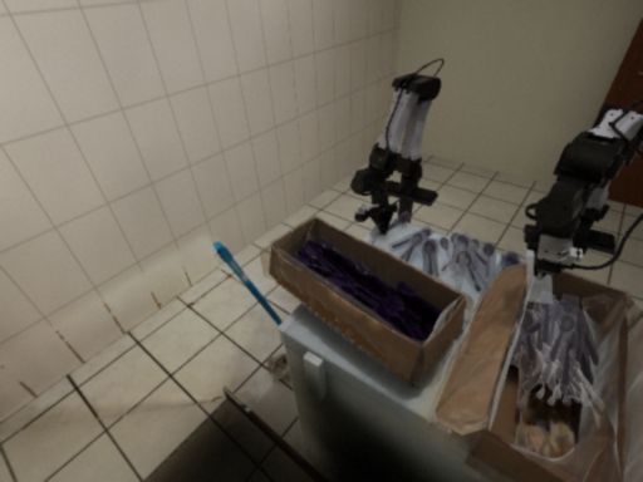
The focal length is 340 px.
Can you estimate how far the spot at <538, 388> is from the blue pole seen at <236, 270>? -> 75.0 centimetres.
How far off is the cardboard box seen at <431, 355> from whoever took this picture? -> 65.3 centimetres.
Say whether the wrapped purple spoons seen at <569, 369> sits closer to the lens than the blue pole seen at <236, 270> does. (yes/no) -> Yes.
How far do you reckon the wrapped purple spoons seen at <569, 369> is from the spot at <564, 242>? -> 26.9 centimetres.
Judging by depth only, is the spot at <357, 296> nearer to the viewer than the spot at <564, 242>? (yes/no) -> No.
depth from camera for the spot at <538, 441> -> 65.9 centimetres.
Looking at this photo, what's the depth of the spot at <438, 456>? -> 76.5 centimetres.
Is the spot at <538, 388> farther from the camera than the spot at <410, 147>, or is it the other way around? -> The spot at <410, 147>.
